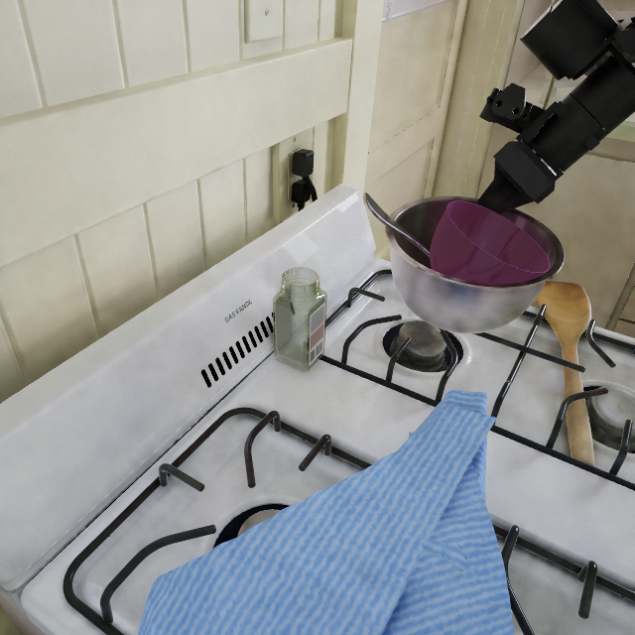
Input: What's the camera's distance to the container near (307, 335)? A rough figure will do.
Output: 57 cm
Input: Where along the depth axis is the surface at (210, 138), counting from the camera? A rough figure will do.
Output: 57 cm
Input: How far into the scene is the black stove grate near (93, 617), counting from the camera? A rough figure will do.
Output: 38 cm
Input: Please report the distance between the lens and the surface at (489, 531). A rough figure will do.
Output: 35 cm
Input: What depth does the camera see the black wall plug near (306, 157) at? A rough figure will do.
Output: 73 cm
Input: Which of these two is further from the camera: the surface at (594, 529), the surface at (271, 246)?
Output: The surface at (271, 246)
